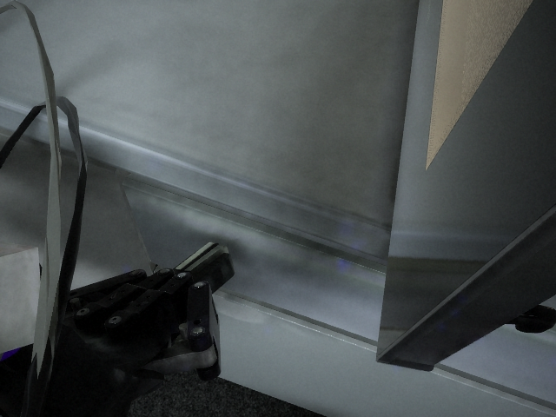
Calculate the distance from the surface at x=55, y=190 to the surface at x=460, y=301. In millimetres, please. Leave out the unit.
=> 119
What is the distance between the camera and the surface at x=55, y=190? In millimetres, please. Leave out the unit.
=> 164
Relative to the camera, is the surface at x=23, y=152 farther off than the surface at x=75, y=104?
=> yes
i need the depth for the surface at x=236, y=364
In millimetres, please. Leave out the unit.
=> 873
